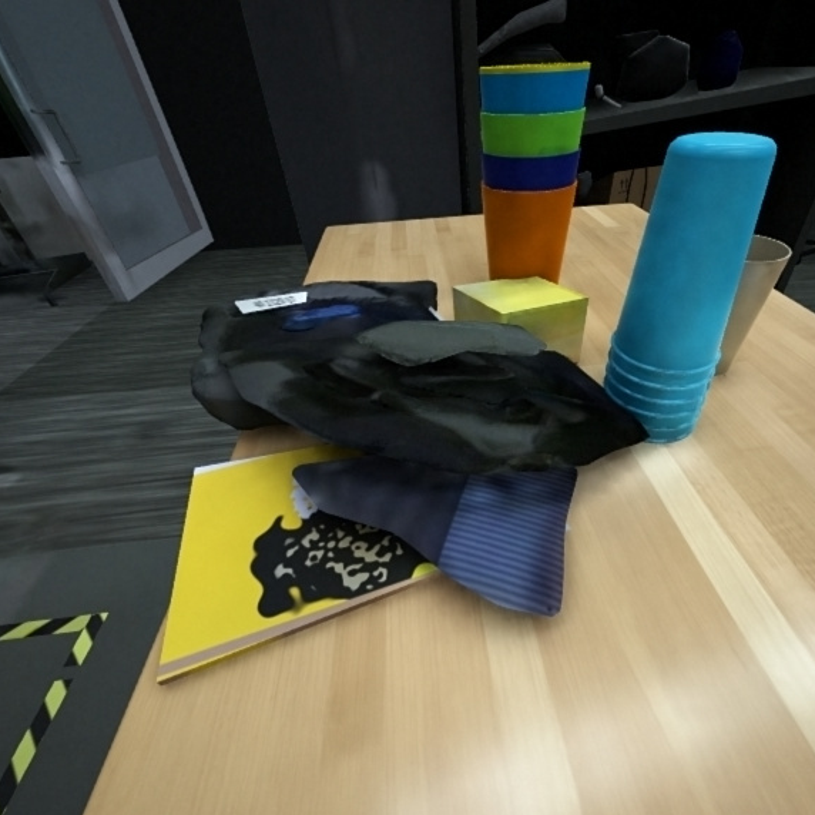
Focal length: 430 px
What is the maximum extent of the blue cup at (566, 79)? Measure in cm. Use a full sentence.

At full length, the blue cup at (566, 79) measures close to 8.4 centimeters.

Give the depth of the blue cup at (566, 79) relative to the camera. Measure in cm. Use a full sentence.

In camera coordinates, the blue cup at (566, 79) has a depth of 32.8 centimeters.

